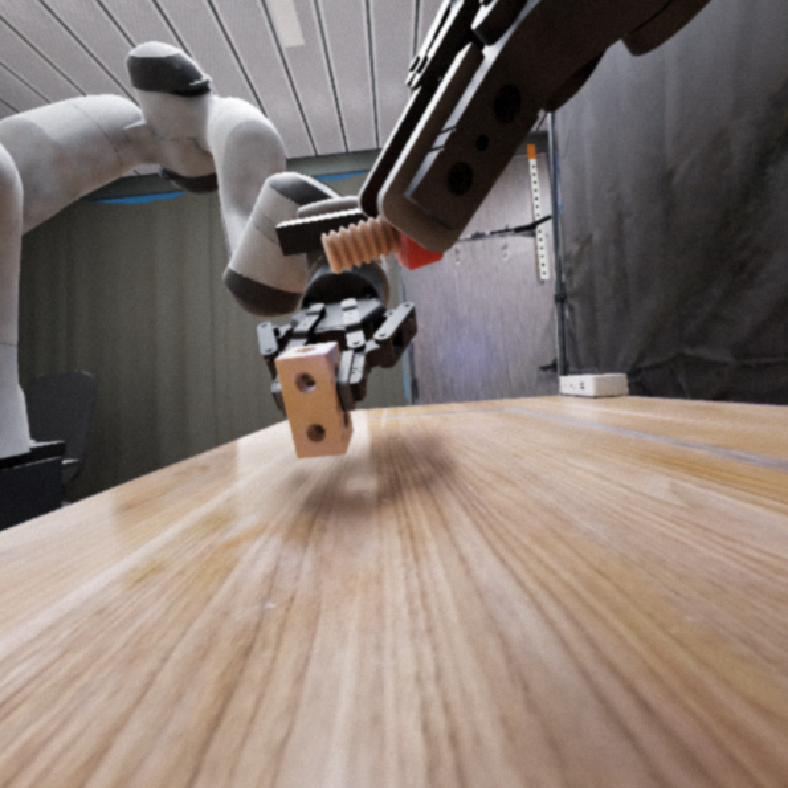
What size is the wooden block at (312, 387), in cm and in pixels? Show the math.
True size: about 6.6 cm
Endpoints: (305, 345), (325, 455)
Size in pixels = sqrt((325 - 305)^2 + (455 - 345)^2) = 112 px
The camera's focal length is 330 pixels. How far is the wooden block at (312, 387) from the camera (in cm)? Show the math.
Distance = focal length * true size / size in pixels = 330 * 6.6 / 112 = 19.4 cm
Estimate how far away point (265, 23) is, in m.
1.349
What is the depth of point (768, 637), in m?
0.080
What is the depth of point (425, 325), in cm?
206.5
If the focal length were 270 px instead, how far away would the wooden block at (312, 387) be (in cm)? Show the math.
Distance = focal length * true size / size in pixels = 270 * 6.6 / 112 = 15.9 cm
